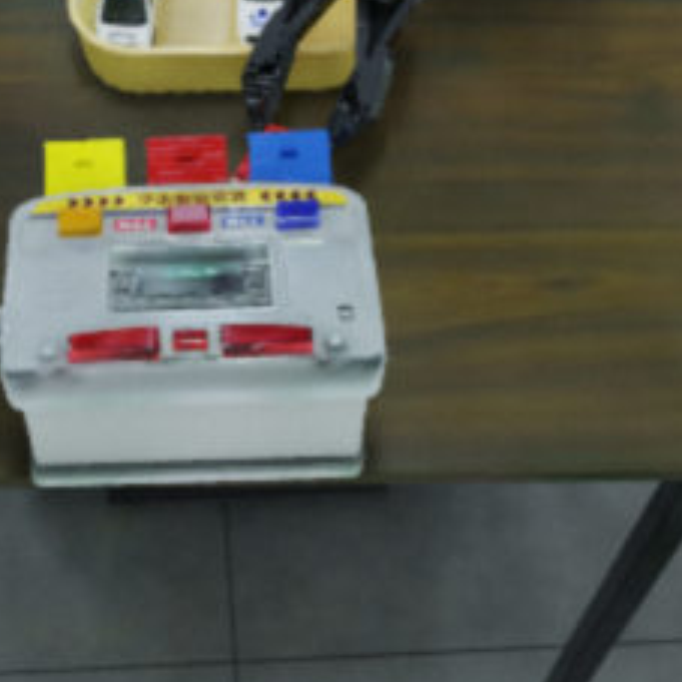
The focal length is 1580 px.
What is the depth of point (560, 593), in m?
1.836
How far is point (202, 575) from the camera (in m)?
1.873
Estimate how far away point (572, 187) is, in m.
1.196
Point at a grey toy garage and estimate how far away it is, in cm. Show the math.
Pixel: (106, 280)
Edges: (180, 135), (196, 480)
Apparent size = √((196 − 180)² + (480 − 135)²) = 345 px
Actual size ≈ 23.9 cm
Depth = focal length × actual size ÷ apparent size = 1580 × 23.9 ÷ 345 = 109.5 cm
